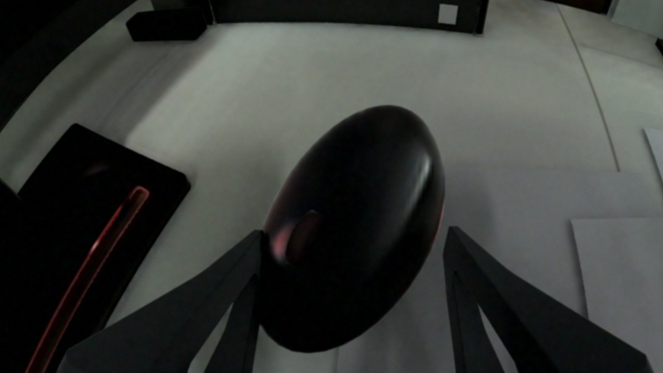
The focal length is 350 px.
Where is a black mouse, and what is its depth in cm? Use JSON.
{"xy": [353, 228], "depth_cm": 10.4}
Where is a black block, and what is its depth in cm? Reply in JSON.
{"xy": [193, 18], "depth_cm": 31.7}
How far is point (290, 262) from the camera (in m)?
0.100
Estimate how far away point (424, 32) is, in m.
0.321
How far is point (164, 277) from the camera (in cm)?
17.4
